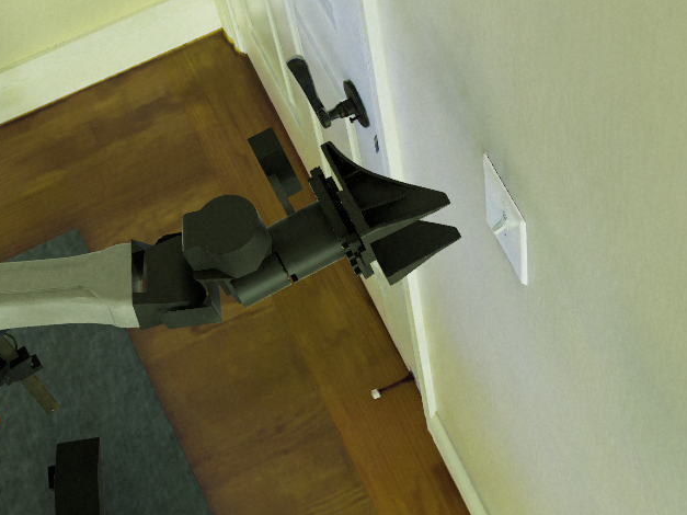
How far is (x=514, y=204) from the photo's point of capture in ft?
4.86

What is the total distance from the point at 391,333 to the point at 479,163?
4.436ft

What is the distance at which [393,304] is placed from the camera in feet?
8.76

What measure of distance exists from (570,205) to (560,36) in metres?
0.21

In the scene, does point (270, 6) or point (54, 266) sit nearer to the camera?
point (54, 266)

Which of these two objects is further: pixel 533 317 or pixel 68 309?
pixel 533 317

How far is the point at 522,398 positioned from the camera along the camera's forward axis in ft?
6.20

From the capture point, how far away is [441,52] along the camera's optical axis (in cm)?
150.8

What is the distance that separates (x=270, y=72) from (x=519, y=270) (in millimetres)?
1461

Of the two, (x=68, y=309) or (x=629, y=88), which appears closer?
(x=629, y=88)

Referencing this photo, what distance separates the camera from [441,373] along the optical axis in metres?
2.46

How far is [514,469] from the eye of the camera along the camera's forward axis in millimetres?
2178

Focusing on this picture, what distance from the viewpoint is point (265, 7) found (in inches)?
102.68

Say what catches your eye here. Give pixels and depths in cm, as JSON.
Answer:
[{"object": "light switch plate", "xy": [517, 225], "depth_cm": 148.8}]

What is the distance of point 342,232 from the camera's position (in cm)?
147.9

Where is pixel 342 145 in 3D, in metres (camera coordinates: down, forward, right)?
(-0.163, 2.436, -0.002)

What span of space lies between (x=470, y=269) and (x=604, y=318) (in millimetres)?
497

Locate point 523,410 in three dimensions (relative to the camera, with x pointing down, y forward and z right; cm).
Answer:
(17.4, 191.8, 20.5)
